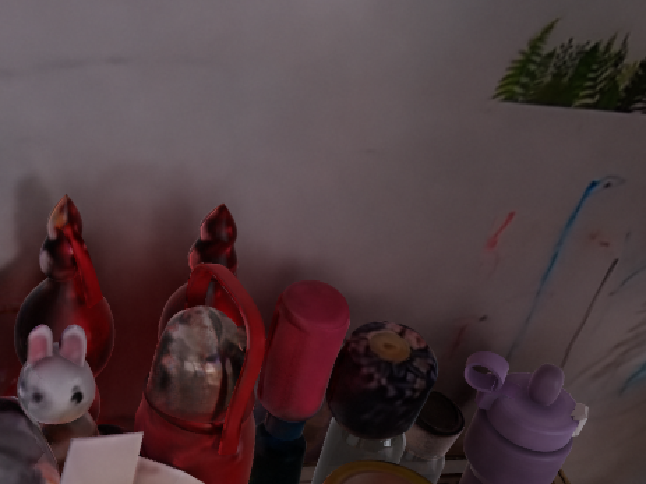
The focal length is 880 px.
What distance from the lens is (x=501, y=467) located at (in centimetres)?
83.1

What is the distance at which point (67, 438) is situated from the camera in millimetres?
563

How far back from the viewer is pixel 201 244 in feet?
2.11

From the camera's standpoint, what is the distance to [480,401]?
83.8 centimetres

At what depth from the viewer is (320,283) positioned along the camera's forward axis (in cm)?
71.8

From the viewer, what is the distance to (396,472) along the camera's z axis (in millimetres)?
686

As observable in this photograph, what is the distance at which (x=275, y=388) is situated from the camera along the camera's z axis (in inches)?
28.50

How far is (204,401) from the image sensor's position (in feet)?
1.86
